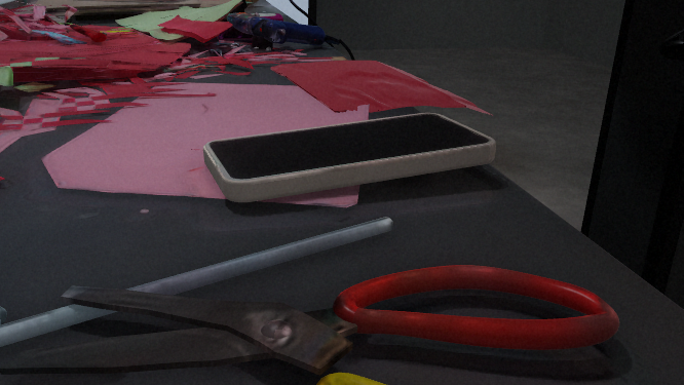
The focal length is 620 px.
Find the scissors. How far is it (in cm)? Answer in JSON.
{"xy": [210, 345], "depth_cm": 20.5}
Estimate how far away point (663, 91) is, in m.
0.735
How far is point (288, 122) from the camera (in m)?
0.487
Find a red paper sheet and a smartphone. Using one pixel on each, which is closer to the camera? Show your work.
Red paper sheet: at (344, 81), depth ≈ 62.7 cm
Smartphone: at (282, 168), depth ≈ 34.5 cm
Comparison: 34.5 < 62.7
Answer: smartphone
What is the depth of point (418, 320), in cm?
21.5
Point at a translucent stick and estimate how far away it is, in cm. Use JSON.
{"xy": [238, 265], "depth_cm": 26.5}
